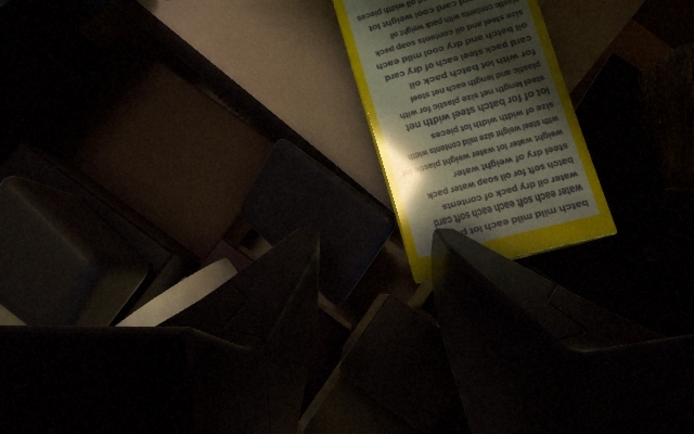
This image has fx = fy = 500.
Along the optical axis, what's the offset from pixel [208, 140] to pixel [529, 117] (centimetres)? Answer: -4.1
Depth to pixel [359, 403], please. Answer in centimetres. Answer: 12.5
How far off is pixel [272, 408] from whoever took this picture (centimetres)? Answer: 6.6
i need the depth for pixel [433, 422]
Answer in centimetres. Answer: 11.9
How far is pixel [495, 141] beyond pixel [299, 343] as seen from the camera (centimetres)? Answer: 3.0
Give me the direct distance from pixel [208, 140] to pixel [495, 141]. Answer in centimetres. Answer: 8.6
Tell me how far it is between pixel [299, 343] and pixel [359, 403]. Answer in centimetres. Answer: 5.0
